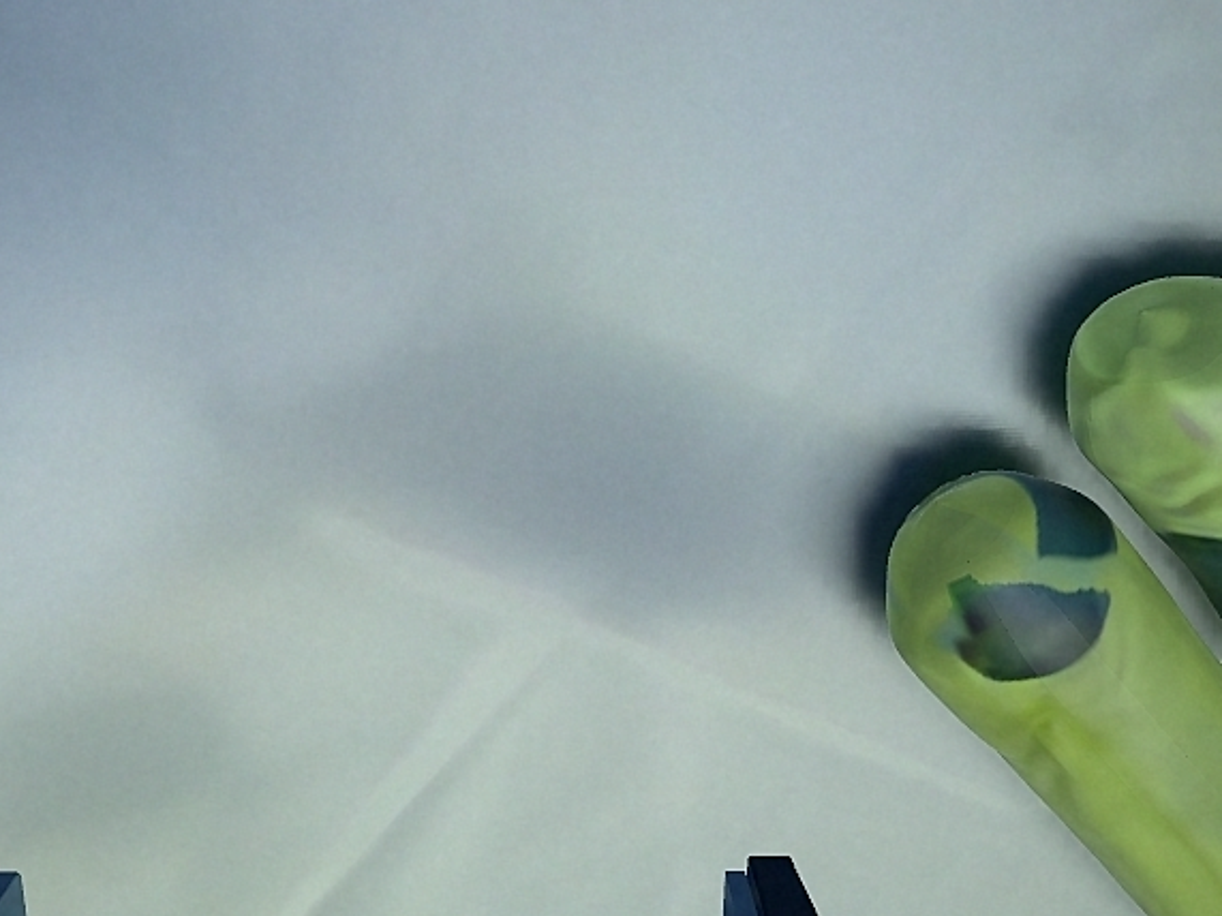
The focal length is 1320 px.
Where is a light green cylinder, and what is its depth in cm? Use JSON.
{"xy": [1118, 709], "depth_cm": 27.3}
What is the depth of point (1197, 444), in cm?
24.8
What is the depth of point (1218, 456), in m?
0.25
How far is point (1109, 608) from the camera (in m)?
0.26
